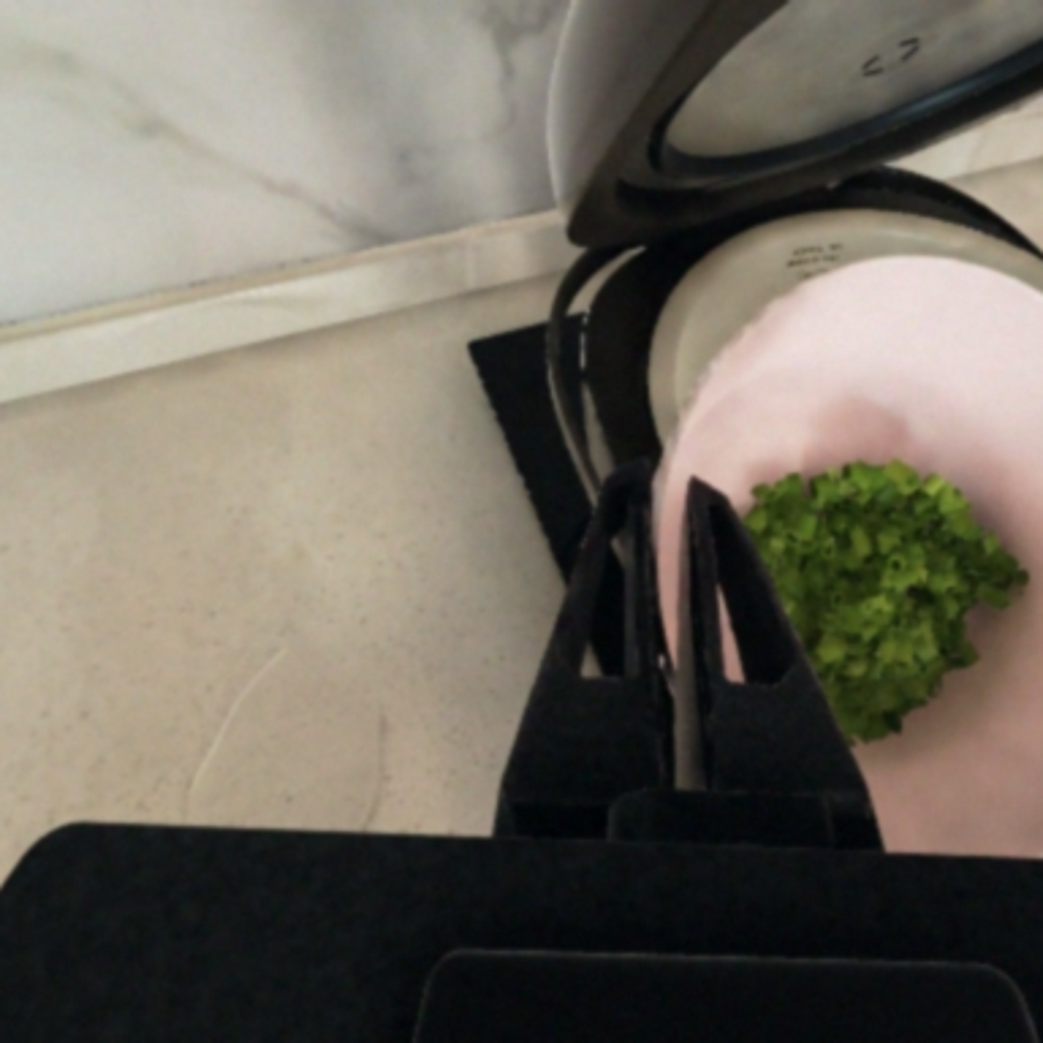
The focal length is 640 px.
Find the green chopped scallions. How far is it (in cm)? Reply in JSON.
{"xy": [846, 615], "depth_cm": 15.3}
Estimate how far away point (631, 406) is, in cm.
27.1
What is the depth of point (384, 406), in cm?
45.5
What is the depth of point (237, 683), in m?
0.361
